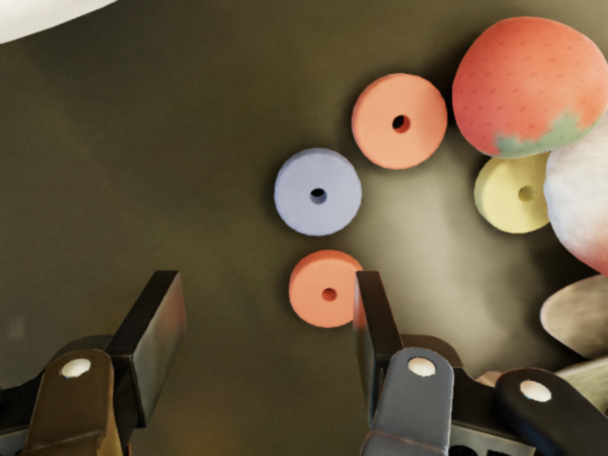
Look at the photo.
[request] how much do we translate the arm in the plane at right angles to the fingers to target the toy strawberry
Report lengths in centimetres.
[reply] Right: 8.2 cm / up: 6.5 cm
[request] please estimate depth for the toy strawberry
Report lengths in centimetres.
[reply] 13.3 cm
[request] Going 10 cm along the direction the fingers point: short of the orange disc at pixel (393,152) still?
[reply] No
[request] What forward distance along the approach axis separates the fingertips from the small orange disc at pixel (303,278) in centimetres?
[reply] 5.7 cm
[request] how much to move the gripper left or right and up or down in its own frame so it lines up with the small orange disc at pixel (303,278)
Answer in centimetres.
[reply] Right: 1.0 cm / down: 2.8 cm
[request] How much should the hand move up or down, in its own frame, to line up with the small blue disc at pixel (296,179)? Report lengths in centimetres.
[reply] Up: 1.9 cm
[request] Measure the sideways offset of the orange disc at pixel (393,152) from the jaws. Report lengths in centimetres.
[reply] Right: 4.7 cm
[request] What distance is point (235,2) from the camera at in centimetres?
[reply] 16.1 cm
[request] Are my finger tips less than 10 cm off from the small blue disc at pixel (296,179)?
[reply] Yes
